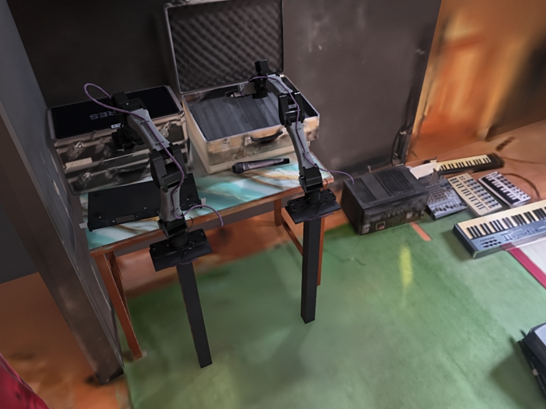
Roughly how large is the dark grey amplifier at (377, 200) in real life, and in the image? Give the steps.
Actual size ≈ 54.7 cm
Opposite edges: (342, 209), (426, 188)
Size in pixels = √((426 − 342)² + (209 − 188)²) = 87 px
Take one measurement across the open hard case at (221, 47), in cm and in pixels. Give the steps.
Actual size ≈ 53.3 cm
Opposite edges: (171, 53), (283, 40)
Size in pixels = √((283 − 171)² + (53 − 40)²) = 113 px
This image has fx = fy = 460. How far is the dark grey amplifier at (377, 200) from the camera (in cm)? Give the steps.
Depth = focal length × actual size / size in pixels = 460 × 54.7 / 87 = 289.2 cm
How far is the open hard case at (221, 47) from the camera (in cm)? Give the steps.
Depth = focal length × actual size / size in pixels = 460 × 53.3 / 113 = 217.0 cm
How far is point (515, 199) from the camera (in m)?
3.098
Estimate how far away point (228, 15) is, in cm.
201.4
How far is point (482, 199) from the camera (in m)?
3.091
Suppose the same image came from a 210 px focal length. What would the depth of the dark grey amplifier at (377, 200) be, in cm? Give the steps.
Depth = focal length × actual size / size in pixels = 210 × 54.7 / 87 = 132.0 cm
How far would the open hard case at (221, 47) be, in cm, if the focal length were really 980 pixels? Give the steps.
Depth = focal length × actual size / size in pixels = 980 × 53.3 / 113 = 462.2 cm
